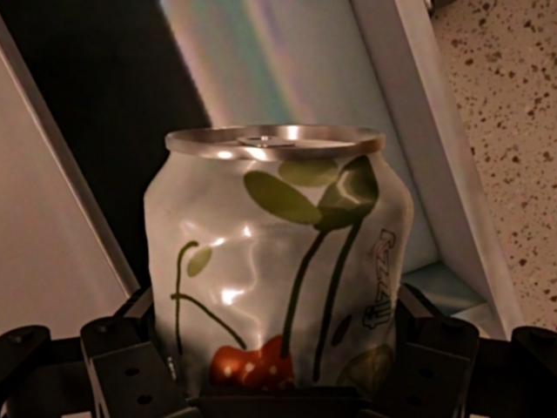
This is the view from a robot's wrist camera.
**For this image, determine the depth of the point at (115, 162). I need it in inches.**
16.6 inches

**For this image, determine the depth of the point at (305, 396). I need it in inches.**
3.3 inches

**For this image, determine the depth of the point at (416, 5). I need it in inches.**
11.4 inches

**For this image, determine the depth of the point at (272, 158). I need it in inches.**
3.3 inches

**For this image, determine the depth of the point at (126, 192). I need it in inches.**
16.9 inches

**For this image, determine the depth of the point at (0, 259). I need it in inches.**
8.2 inches

